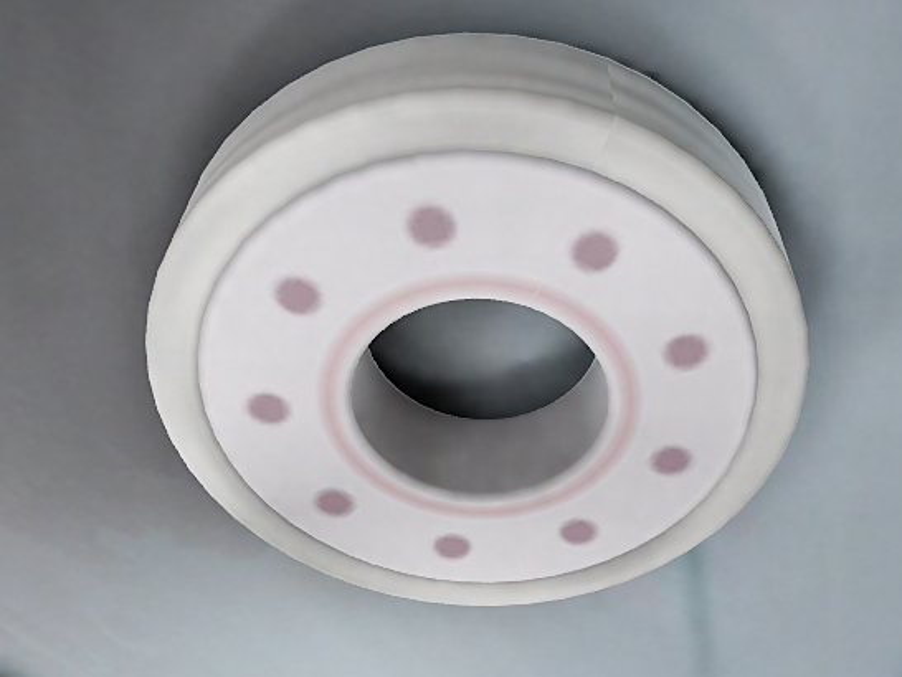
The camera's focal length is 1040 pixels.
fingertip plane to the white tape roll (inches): 0.4
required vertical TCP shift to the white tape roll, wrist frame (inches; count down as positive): -1.3
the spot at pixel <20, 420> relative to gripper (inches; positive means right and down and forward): (-1.9, -0.3, +1.2)
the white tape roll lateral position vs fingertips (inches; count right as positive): -0.5
